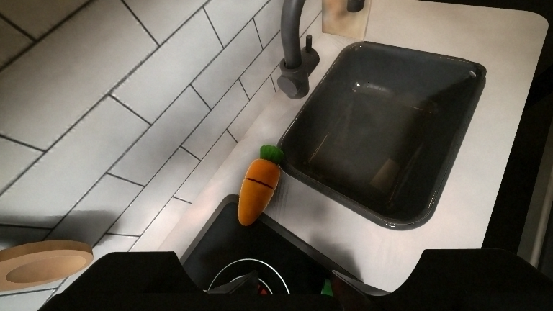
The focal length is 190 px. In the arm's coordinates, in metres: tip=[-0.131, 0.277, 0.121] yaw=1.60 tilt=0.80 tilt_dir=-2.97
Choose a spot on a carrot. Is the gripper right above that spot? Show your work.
Carrot: pixel (255, 193)
Where the gripper would land: (301, 268)
Gap right in the picture ≈ -0.039 m
Gap up in the picture ≈ 0.069 m
Picture right, in the arm's axes = (cos(yaw), sin(yaw)) = (cos(1.60), sin(1.60)) = (-0.029, 1.000)
Picture up, in the arm's axes = (-sin(yaw), cos(yaw)) = (-1.000, -0.029)
Move = gap right × picture right + gap up × picture up = -0.039 × (-0.029, 1.000) + 0.069 × (-1.000, -0.029) = (-0.068, -0.041) m
New position = tip + move = (-0.131, 0.277) + (-0.068, -0.041) = (-0.199, 0.236) m
Length of the move = √((-0.068)² + (-0.041)²) = 0.079 m
Lined up (within 0.02 m)? 0.079 ≥ 0.02, so no
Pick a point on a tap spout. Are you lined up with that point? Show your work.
Tap spout: pixel (292, 17)
Where the gripper would land: (301, 268)
Gap right in the picture ≈ 0.018 m (measured in the arm's xy plane; from this camera angle, the point appears left of the landing spot)
Gap up in the picture ≈ 0.226 m
Picture right, in the arm's axes = (cos(yaw), sin(yaw)) = (cos(1.60), sin(1.60)) = (-0.029, 1.000)
Picture up, in the arm's axes = (-sin(yaw), cos(yaw)) = (-1.000, -0.029)
Move = gap right × picture right + gap up × picture up = 0.018 × (-0.029, 1.000) + 0.226 × (-1.000, -0.029) = (-0.227, 0.011) m
New position = tip + move = (-0.131, 0.277) + (-0.227, 0.011) = (-0.358, 0.288) m
Length of the move = √((-0.227)² + 0.011²) = 0.227 m
Lined up (within 0.02 m)? 0.227 ≥ 0.02, so no
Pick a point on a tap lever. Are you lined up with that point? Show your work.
Tap lever: pixel (308, 37)
Where the gripper would land: (301, 268)
Gap right in the picture ≈ 0.033 m
Gap up in the picture ≈ 0.257 m
Picture right, in the arm's axes = (cos(yaw), sin(yaw)) = (cos(1.60), sin(1.60)) = (-0.029, 1.000)
Picture up, in the arm's axes = (-sin(yaw), cos(yaw)) = (-1.000, -0.029)
Move = gap right × picture right + gap up × picture up = 0.033 × (-0.029, 1.000) + 0.257 × (-1.000, -0.029) = (-0.258, 0.026) m
New position = tip + move = (-0.131, 0.277) + (-0.258, 0.026) = (-0.389, 0.303) m
Length of the move = √((-0.258)² + 0.026²) = 0.259 m
Lined up (within 0.02 m)? 0.259 ≥ 0.02, so no
